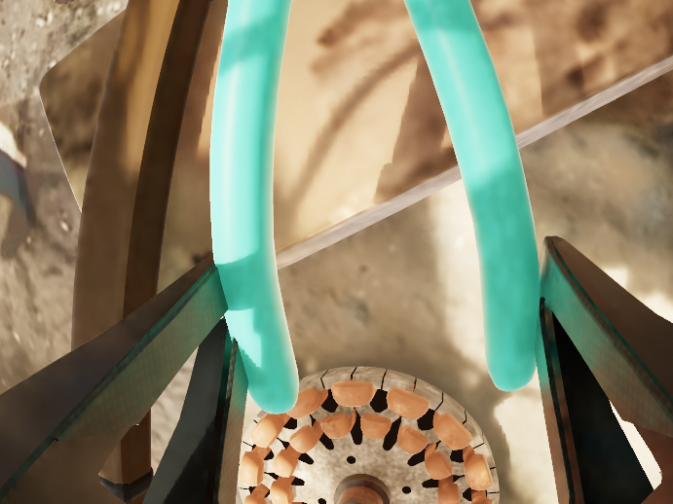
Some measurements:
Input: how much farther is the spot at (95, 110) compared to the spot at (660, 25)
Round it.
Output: 4 centimeters.
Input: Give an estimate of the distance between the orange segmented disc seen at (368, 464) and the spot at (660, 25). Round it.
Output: 22 centimeters.
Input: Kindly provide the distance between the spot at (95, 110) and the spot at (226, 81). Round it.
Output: 12 centimeters.
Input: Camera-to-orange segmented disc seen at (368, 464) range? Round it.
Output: 22 centimeters.
